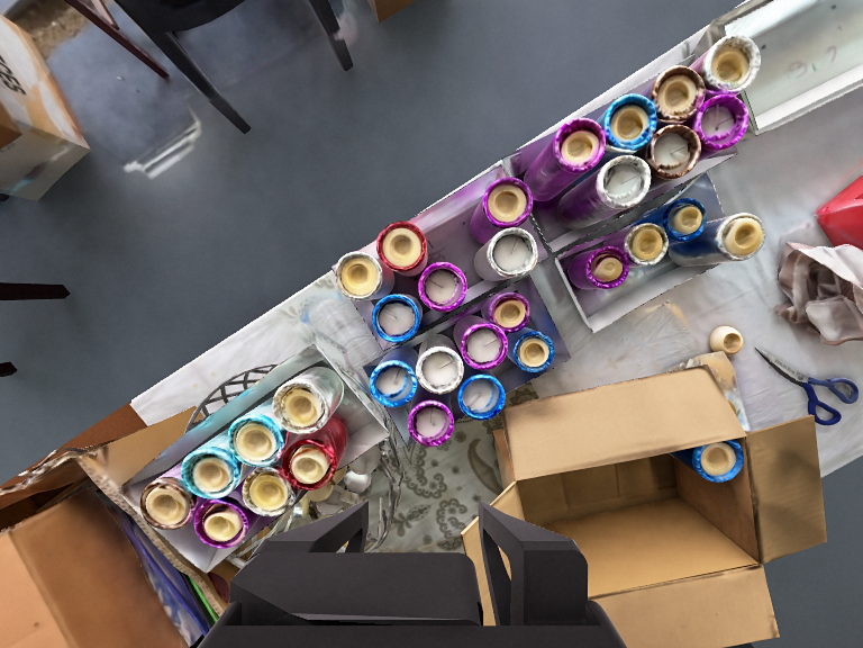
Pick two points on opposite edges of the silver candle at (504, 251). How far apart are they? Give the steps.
Physical size ~ 5.0 cm
Edges: (500, 230), (510, 278)
Apparent size = sqrt((510 - 500)**2 + (278 - 230)**2) = 49 px
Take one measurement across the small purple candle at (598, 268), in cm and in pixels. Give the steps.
Physical size ~ 4.8 cm
Edges: (598, 248), (598, 289)
Apparent size = 289 - 248 = 41 px
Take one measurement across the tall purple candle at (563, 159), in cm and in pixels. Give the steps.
Physical size ~ 4.8 cm
Edges: (548, 144), (580, 176)
Apparent size = sqrt((580 - 548)**2 + (176 - 144)**2) = 45 px
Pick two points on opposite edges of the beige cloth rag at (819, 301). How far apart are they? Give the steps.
Physical size ~ 11.7 cm
Edges: (819, 334), (821, 246)
Apparent size = sqrt((821 - 819)**2 + (334 - 246)**2) = 88 px
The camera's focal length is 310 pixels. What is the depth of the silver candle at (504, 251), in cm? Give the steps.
Distance = focal length * physical size / apparent size = 310 * 5.0 / 49 = 31.6 cm
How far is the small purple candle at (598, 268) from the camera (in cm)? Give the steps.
Distance = focal length * physical size / apparent size = 310 * 4.8 / 41 = 36.3 cm
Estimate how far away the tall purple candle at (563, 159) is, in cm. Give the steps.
Distance = focal length * physical size / apparent size = 310 * 4.8 / 45 = 33.1 cm
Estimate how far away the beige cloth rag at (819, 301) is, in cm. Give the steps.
Distance = focal length * physical size / apparent size = 310 * 11.7 / 88 = 41.2 cm
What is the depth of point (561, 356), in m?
0.418
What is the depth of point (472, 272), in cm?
42.9
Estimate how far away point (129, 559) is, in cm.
38.3
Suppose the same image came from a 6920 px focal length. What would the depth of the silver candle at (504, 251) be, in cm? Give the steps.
Distance = focal length * physical size / apparent size = 6920 * 5.0 / 49 = 706.1 cm
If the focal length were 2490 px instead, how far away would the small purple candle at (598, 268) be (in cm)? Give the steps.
Distance = focal length * physical size / apparent size = 2490 * 4.8 / 41 = 291.5 cm
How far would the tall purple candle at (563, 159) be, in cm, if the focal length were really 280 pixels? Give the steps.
Distance = focal length * physical size / apparent size = 280 * 4.8 / 45 = 29.9 cm
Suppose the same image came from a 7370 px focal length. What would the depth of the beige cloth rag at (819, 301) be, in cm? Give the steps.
Distance = focal length * physical size / apparent size = 7370 * 11.7 / 88 = 979.9 cm
